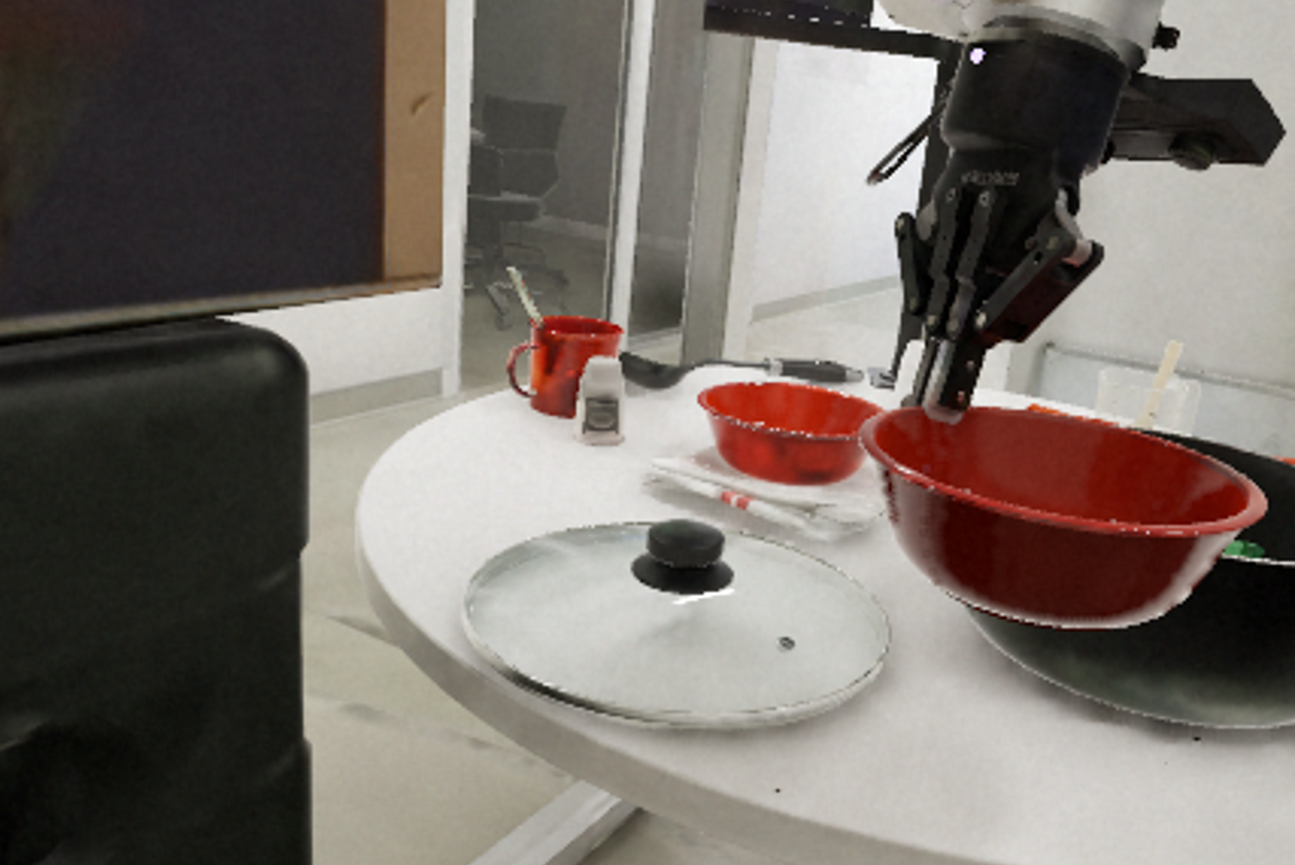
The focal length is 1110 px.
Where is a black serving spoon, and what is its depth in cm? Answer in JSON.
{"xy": [647, 380], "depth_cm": 111.6}
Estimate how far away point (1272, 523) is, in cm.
74.0
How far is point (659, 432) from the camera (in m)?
1.01
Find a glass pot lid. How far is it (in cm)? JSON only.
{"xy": [783, 626], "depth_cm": 60.2}
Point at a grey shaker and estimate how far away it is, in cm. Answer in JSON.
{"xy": [605, 429], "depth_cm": 94.4}
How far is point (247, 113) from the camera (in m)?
0.37
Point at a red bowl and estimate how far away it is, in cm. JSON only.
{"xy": [1023, 481], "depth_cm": 52.8}
